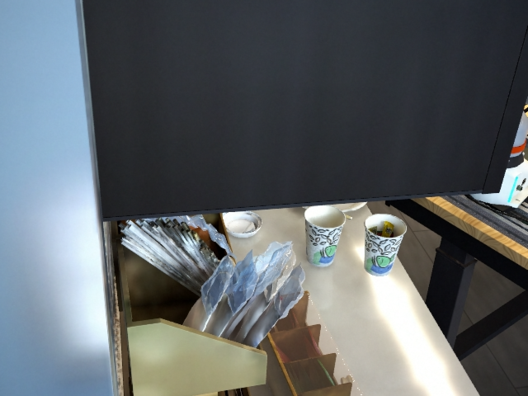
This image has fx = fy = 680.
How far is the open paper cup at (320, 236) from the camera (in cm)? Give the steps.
Physical span ≈ 7.3 cm
Endpoints: (306, 237), (340, 235)
Span in pixels = √((340 − 306)² + (237 − 235)²) = 34 px
Depth = focal length × physical span / span in pixels = 680 × 7.3 / 34 = 146.0 cm
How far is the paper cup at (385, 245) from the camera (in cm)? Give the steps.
Physical span ≈ 13.3 cm
Endpoints: (385, 213), (385, 276)
Span in pixels = 276 − 213 = 63 px
Depth = focal length × physical span / span in pixels = 680 × 13.3 / 63 = 143.6 cm
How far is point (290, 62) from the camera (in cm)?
51.1
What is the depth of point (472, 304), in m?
2.706
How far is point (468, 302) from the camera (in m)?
2.713
